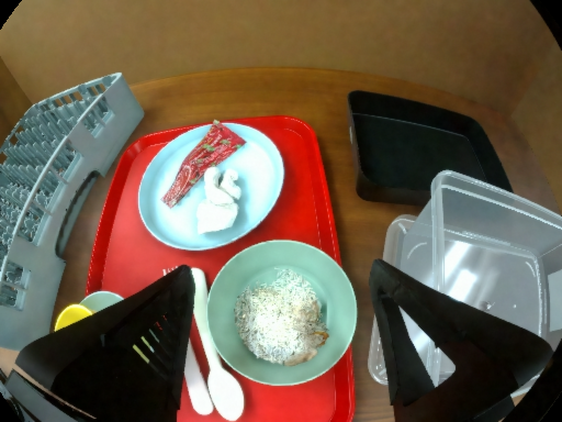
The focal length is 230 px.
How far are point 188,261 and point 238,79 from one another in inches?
14.44

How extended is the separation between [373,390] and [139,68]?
29.12 inches

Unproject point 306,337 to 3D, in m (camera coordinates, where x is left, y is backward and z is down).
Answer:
(-0.023, -0.186, 0.115)

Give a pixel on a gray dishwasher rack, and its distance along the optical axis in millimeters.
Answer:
(105, 136), 292 millimeters

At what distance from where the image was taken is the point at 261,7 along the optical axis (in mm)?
313

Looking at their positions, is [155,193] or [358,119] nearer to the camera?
[155,193]

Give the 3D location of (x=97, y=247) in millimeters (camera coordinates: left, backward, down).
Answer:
(238, -229, 48)

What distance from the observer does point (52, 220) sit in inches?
8.23

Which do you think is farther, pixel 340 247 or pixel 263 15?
pixel 263 15

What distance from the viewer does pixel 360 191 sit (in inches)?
10.15

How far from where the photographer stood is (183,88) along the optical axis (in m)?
0.411

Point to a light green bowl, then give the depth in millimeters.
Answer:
[222,320], 181 millimeters

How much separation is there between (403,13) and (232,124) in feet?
1.302

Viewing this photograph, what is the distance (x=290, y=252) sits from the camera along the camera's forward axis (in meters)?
0.203

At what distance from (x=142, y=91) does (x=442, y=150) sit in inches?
25.12

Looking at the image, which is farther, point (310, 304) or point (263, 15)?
point (263, 15)

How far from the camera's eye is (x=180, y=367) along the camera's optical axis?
0.234 feet

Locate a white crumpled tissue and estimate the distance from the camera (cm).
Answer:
(210, 210), 24.8 cm

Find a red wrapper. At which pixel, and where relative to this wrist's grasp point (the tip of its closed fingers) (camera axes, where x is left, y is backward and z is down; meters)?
(216, 153), offset (0.085, -0.193, -0.105)

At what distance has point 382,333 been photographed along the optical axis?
0.080 m

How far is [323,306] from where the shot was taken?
0.676ft
